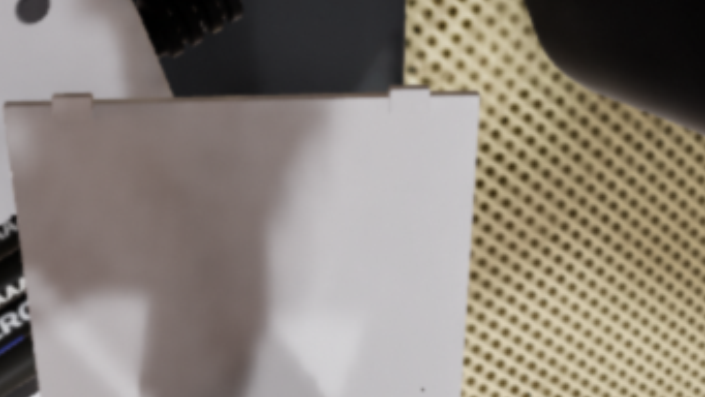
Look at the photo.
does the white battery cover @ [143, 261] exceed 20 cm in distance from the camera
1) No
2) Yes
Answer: 1) No
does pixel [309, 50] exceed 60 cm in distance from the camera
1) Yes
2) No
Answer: 2) No
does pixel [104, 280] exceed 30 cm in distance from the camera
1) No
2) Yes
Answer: 1) No
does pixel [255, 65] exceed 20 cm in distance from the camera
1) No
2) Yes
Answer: 2) Yes
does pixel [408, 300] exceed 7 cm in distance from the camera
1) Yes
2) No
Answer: 1) Yes
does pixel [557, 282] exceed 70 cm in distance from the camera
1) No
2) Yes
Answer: 1) No
